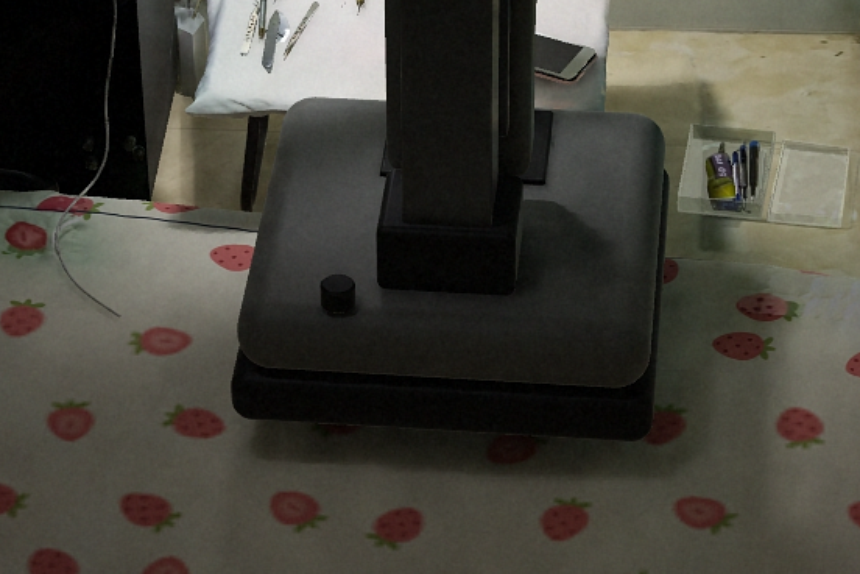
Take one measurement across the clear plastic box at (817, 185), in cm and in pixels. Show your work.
Actual span ≈ 9.5 cm
Edge pixels: (774, 180), (845, 189)
Span in the image = √((845 − 774)² + (189 − 180)²) = 72 px
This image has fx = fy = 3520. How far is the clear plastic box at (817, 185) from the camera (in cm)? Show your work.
Depth = focal length × actual span ÷ span in the image = 3520 × 9.5 ÷ 72 = 464.4 cm
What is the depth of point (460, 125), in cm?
391.8
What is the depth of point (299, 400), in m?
4.056
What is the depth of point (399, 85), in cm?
405.9
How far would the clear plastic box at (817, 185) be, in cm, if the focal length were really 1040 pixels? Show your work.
Depth = focal length × actual span ÷ span in the image = 1040 × 9.5 ÷ 72 = 137.2 cm
